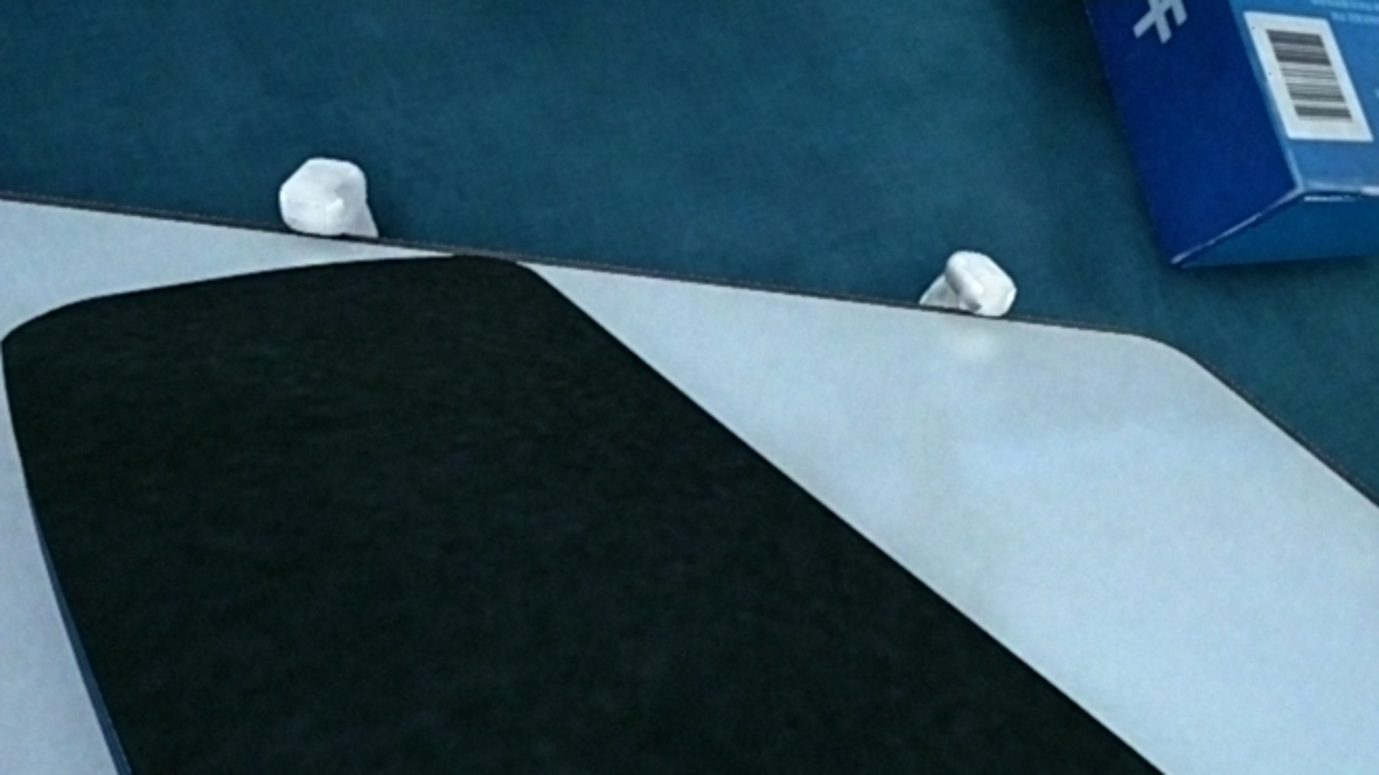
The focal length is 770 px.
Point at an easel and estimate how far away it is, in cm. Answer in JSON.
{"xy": [310, 194], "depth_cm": 14.0}
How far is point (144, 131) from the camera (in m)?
0.17
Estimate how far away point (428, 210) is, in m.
0.19
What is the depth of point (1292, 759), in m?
0.09
